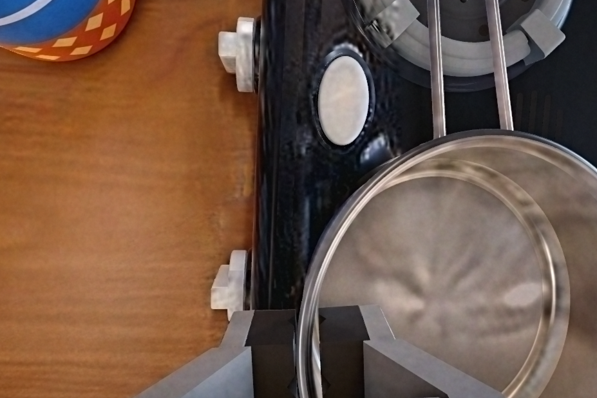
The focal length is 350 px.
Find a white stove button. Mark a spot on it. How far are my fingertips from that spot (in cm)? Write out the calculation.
Where the fingertips would meet: pixel (308, 332), depth: about 8.6 cm
White stove button: pixel (337, 118), depth: about 11.6 cm
Ahead = object depth - fingertip depth = 11.6 - 8.6 = 3.0 cm
Right of the fingertips: about 1.0 cm
Down from the fingertips: about -5.8 cm
Distance = sqrt(ahead^2 + right^2 + down^2) = sqrt(3.0^2 + 1.0^2 + (-5.8)^2) = 6.6 cm
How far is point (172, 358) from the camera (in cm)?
16.1
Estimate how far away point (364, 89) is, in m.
0.117
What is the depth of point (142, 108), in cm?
15.1
